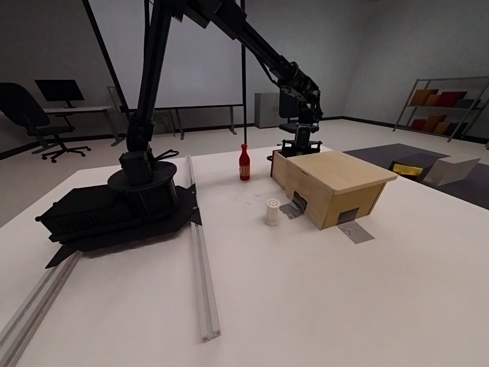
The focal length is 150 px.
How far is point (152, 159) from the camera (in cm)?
28.4
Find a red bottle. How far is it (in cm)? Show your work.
Pixel: (244, 172)
Edges: (244, 143), (244, 180)
Size in the image = 180 − 143 = 37 px
Real size ≈ 11.1 cm
Depth = focal length × real size / size in the image = 150 × 11.1 / 37 = 45.0 cm
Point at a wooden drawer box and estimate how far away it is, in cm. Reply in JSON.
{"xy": [331, 186], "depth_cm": 25.0}
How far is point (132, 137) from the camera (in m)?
0.245
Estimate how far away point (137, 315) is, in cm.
19.5
